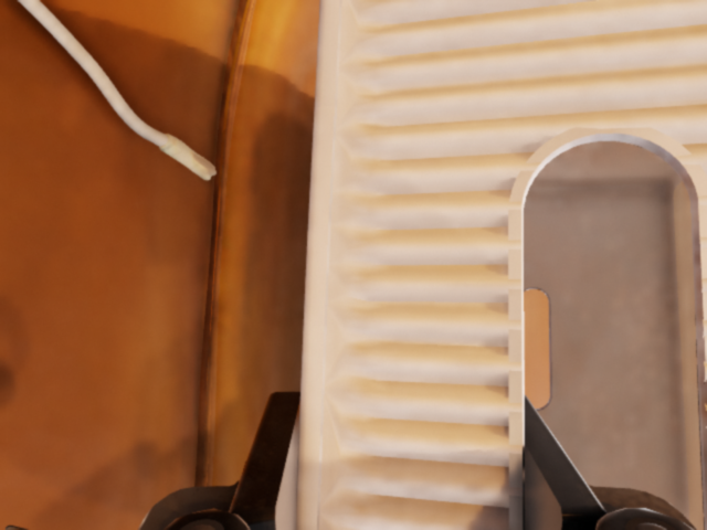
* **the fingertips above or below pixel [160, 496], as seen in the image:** above
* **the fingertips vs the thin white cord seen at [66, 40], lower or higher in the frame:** lower
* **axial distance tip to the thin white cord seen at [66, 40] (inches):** 5
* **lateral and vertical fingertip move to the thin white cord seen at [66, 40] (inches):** left by 5, then up by 4
